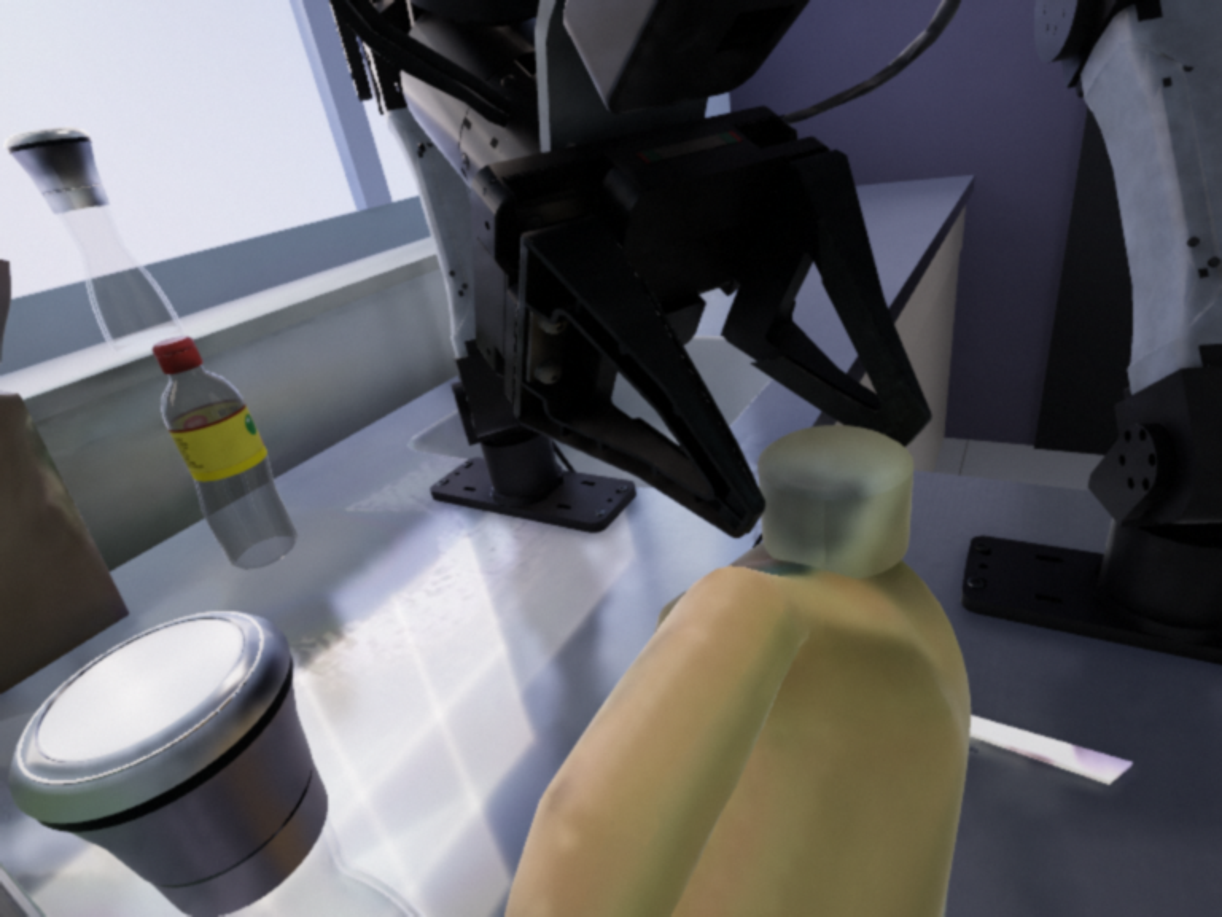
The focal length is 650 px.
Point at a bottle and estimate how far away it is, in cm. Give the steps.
Pixel: (206, 405)
Opposite edges: (174, 337), (268, 563)
Size in pixels = √((268 - 174)² + (563 - 337)²) = 245 px
Real size ≈ 20.0 cm
Depth = focal length · real size / size in pixels = 650 · 20.0 / 245 = 53.1 cm
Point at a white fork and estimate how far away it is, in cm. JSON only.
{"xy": [1092, 761], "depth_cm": 30.3}
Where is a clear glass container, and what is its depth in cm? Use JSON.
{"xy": [124, 303], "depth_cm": 61.8}
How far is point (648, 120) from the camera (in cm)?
18.2
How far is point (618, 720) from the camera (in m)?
0.10
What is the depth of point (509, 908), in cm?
8.9
